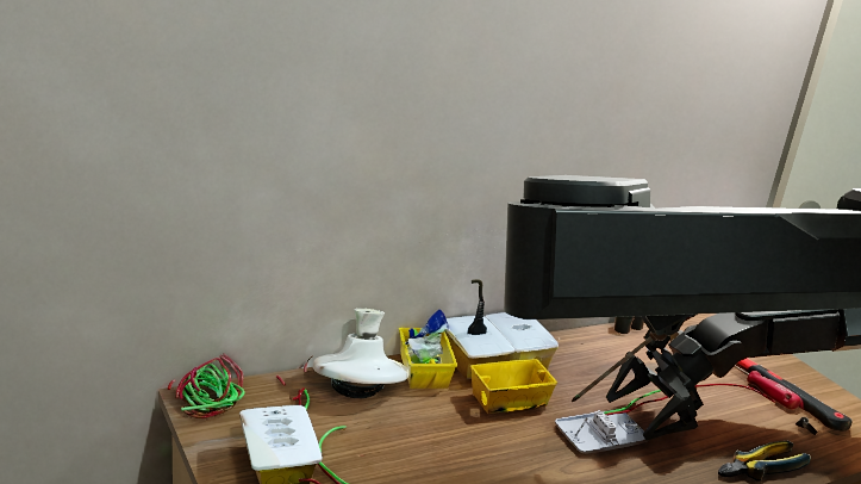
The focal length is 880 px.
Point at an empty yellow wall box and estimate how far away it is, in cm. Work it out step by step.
Position in the image: (491, 382)
Edge pixels: (472, 390), (556, 381)
Size in the image = √((556 - 472)² + (390 - 381)²) = 84 px
Physical size ≈ 12.4 cm
Distance from the camera = focal length × physical size / size in the image = 880 × 12.4 / 84 = 129.9 cm
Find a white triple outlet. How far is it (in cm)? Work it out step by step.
Position in the image: (274, 439)
Edge pixels: (249, 454), (316, 438)
Size in the image = √((316 - 249)² + (454 - 438)²) = 69 px
Physical size ≈ 8.1 cm
Distance from the camera = focal length × physical size / size in the image = 880 × 8.1 / 69 = 103.3 cm
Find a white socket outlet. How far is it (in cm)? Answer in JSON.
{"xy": [598, 423], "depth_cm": 127.7}
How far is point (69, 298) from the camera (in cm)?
107.1
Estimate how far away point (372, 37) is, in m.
1.131
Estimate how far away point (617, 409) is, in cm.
133.3
